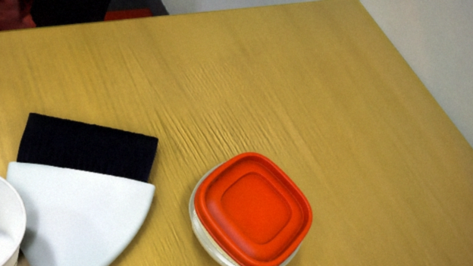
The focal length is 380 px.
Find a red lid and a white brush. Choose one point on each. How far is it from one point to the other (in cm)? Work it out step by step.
Red lid: at (278, 223), depth: about 39.0 cm
White brush: at (94, 204), depth: about 38.4 cm
Gap in the image plane: about 18.7 cm
Depth gap = 39.0 - 38.4 = 0.6 cm
Total distance = sqrt(gap in the image plane^2 + depth gap^2) = sqrt(18.7^2 + 0.6^2) = 18.7 cm
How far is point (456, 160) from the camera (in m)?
0.67
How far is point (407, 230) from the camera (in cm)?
55.5
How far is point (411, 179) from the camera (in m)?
0.61
